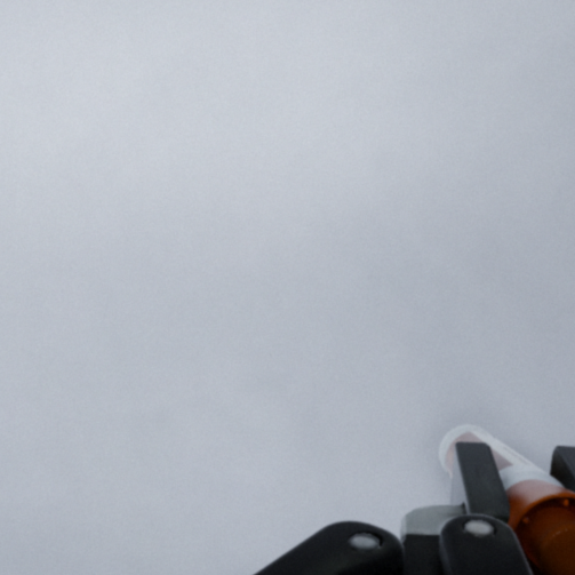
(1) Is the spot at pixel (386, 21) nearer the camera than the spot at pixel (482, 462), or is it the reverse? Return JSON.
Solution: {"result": "spot at pixel (482, 462)"}
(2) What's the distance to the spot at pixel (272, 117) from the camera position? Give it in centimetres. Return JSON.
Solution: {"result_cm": 26.3}
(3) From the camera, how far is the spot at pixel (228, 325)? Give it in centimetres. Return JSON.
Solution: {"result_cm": 25.9}
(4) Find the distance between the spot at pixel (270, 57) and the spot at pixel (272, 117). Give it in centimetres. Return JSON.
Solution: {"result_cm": 1.9}
